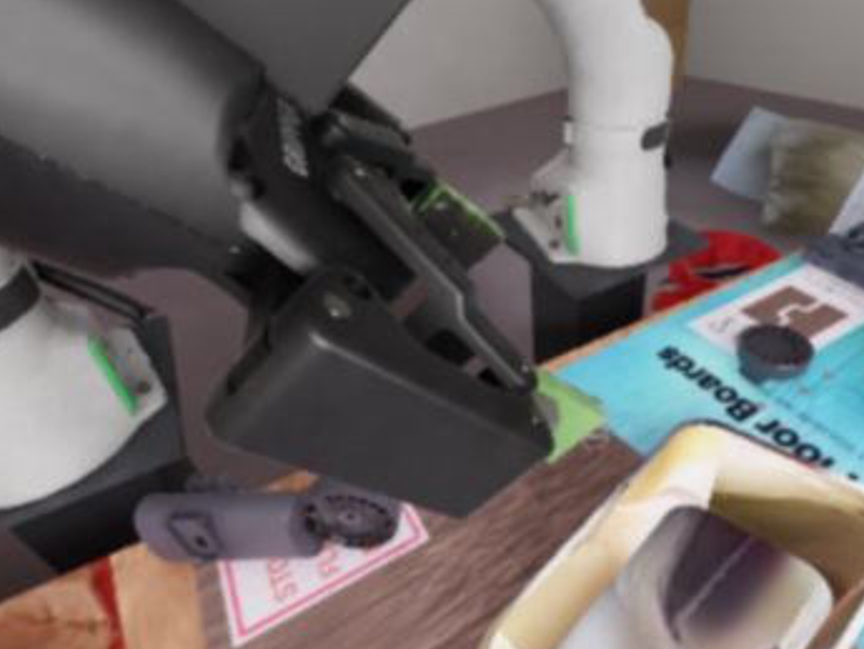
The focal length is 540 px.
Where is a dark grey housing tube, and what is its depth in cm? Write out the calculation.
Position in the image: (354, 524)
Edge pixels: (135, 520), (400, 511)
Span in pixels = sqrt((400 - 135)**2 + (520 - 511)**2) = 265 px
Real span ~ 16.6 cm
Depth = focal length * real span / span in pixels = 540 * 16.6 / 265 = 33.8 cm
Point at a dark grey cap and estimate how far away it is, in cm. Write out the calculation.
Position in the image: (795, 357)
Edge pixels: (736, 354), (813, 354)
Span in pixels = 813 - 736 = 77 px
Real span ~ 6.4 cm
Depth = focal length * real span / span in pixels = 540 * 6.4 / 77 = 44.9 cm
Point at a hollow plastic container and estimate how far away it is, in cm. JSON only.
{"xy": [792, 560], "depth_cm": 34.7}
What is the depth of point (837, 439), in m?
0.42
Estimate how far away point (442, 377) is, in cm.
9.2
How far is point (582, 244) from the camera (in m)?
0.65
